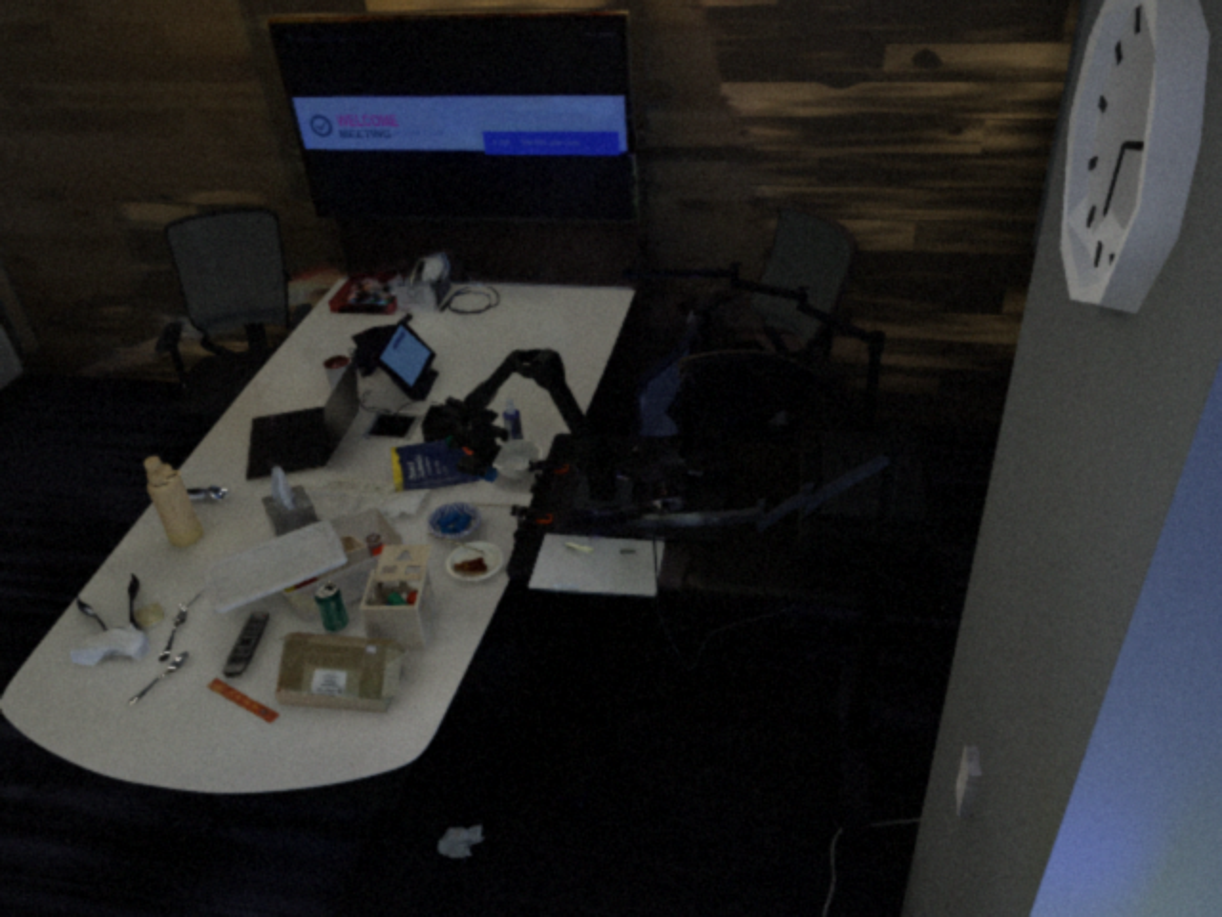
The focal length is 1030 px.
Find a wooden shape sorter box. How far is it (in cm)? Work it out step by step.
Location: (405, 621)
Endpoints: (362, 597), (433, 597)
Span in the image = 433 - 362 = 71 px
True span: about 16.9 cm
Distance = focal length * true span / span in the image = 1030 * 16.9 / 71 = 245.2 cm
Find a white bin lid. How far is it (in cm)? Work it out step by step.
Location: (237, 579)
Endpoints: (206, 591), (339, 540)
Span in the image = sqrt((339 - 206)^2 + (591 - 540)^2) = 142 px
True span: about 33.8 cm
Distance = focal length * true span / span in the image = 1030 * 33.8 / 142 = 245.2 cm
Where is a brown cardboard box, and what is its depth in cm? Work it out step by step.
Location: (316, 658)
Endpoints: (279, 668), (400, 677)
Span in the image = sqrt((400 - 279)^2 + (677 - 668)^2) = 121 px
True span: about 28.4 cm
Distance = focal length * true span / span in the image = 1030 * 28.4 / 121 = 241.8 cm
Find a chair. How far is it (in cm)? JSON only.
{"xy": [249, 256], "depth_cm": 418.8}
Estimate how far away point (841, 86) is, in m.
3.647
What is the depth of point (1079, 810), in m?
1.130
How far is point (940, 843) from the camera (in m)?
1.992
